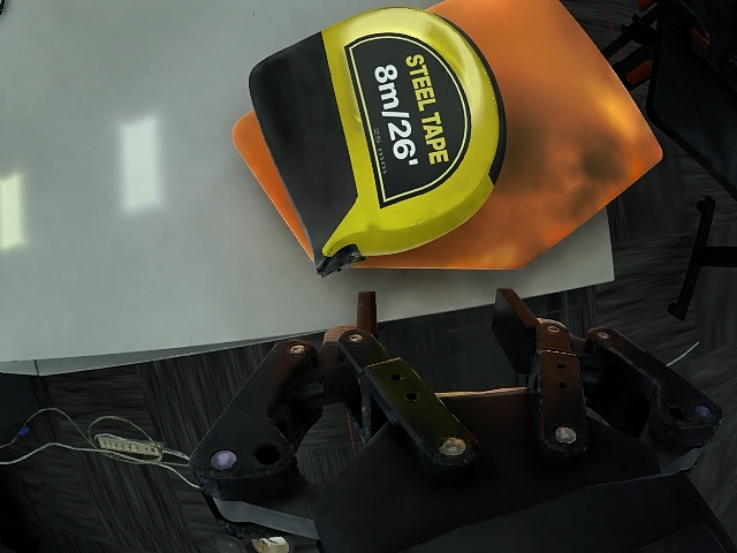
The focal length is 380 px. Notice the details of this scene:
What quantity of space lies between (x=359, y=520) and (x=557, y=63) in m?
0.199

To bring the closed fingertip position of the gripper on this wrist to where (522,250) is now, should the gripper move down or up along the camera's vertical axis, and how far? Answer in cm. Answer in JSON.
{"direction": "up", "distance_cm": 2.5}

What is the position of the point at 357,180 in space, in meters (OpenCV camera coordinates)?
(-0.003, -0.028, 0.107)

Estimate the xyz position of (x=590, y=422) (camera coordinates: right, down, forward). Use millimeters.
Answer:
(56, 37, 80)

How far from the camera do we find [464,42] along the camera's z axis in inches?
3.83

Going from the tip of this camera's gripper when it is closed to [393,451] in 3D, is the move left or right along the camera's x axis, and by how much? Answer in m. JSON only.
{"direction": "left", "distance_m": 0.025}

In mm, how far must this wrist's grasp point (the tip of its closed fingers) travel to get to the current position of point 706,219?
1764

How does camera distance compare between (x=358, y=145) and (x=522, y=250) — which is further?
(x=522, y=250)

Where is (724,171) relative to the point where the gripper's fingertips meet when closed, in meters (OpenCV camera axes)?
(0.455, -0.157, 0.169)

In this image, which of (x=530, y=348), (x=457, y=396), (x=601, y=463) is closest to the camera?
(x=601, y=463)

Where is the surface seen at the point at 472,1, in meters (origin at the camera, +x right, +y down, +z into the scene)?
(0.051, -0.136, 0.148)

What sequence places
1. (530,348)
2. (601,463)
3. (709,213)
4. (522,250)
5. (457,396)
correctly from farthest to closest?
(709,213) > (522,250) > (530,348) > (457,396) > (601,463)

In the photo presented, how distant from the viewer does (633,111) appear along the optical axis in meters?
0.151

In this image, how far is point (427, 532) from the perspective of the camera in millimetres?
57

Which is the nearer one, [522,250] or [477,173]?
[477,173]

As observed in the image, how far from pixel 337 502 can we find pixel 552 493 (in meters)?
0.043

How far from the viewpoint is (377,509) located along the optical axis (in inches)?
2.48

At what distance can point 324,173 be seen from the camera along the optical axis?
0.108 metres

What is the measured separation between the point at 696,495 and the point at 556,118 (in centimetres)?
16.4

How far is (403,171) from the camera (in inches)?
4.12

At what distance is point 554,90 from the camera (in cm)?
15.1

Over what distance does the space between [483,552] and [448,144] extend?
9.8 centimetres

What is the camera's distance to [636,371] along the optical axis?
3.73 inches

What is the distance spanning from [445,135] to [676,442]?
0.108 metres

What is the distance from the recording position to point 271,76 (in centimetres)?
10.8

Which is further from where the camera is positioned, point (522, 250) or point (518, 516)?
point (522, 250)

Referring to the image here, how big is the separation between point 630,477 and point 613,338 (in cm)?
6.2
